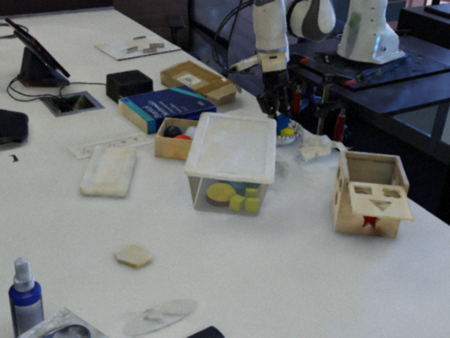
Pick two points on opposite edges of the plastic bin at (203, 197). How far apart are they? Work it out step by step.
Actual size ~ 16.8 cm
Edges: (191, 193), (263, 200)
Apparent size = sqrt((263 - 191)**2 + (200 - 193)**2) = 72 px
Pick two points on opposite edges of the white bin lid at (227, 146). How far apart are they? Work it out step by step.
Actual size ~ 20.5 cm
Edges: (191, 143), (275, 151)
Apparent size = sqrt((275 - 191)**2 + (151 - 143)**2) = 84 px
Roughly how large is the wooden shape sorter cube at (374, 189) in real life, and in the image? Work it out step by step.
Actual size ~ 19.8 cm
Edges: (370, 235), (378, 153)
Apparent size = sqrt((378 - 370)**2 + (235 - 153)**2) = 82 px
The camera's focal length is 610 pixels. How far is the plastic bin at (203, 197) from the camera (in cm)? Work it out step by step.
Distance = focal length * actual size / apparent size = 610 * 16.8 / 72 = 142.3 cm
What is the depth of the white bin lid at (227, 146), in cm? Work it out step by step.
Distance = focal length * actual size / apparent size = 610 * 20.5 / 84 = 148.9 cm
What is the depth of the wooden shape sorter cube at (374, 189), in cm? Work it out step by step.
Distance = focal length * actual size / apparent size = 610 * 19.8 / 82 = 147.3 cm
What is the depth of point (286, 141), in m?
1.778
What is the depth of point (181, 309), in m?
1.155
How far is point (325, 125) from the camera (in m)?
1.995
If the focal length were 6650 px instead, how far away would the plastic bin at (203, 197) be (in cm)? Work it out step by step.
Distance = focal length * actual size / apparent size = 6650 * 16.8 / 72 = 1551.7 cm
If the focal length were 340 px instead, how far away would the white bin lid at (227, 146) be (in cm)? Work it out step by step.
Distance = focal length * actual size / apparent size = 340 * 20.5 / 84 = 83.0 cm
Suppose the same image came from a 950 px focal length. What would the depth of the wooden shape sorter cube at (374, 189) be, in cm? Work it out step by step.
Distance = focal length * actual size / apparent size = 950 * 19.8 / 82 = 229.4 cm
